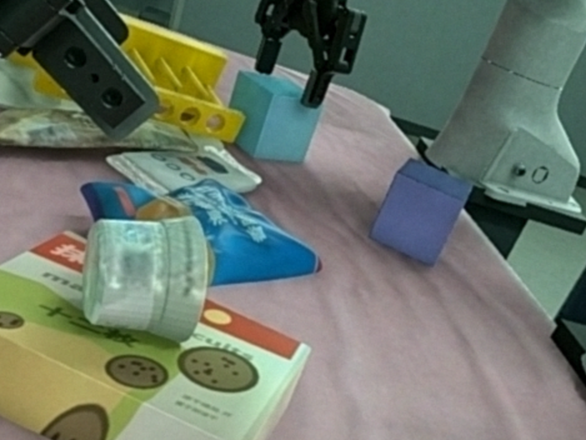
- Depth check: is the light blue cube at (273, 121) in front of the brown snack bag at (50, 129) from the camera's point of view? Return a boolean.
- false
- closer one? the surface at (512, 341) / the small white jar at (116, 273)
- the small white jar at (116, 273)
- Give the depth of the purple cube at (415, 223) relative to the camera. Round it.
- 0.64 m
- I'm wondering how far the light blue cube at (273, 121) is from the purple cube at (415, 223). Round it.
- 0.20 m
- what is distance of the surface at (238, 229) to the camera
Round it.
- 0.51 m
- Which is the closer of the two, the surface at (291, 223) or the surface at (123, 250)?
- the surface at (123, 250)
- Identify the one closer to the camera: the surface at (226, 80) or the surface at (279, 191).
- the surface at (279, 191)
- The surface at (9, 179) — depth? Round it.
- 0.52 m
